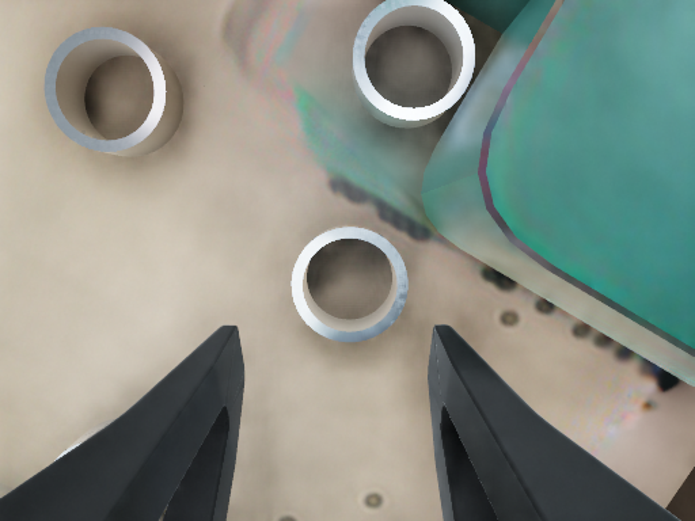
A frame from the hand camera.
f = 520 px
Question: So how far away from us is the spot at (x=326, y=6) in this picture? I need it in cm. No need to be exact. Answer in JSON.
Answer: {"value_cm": 11}

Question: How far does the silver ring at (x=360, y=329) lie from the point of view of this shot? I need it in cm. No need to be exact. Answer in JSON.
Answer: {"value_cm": 11}

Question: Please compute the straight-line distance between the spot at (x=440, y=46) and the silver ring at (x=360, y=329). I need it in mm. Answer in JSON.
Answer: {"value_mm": 62}

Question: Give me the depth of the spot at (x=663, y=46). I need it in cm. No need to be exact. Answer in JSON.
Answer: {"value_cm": 6}

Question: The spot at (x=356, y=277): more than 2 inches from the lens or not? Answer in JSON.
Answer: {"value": true}

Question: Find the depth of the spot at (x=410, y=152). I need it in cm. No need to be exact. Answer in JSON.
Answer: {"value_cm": 11}

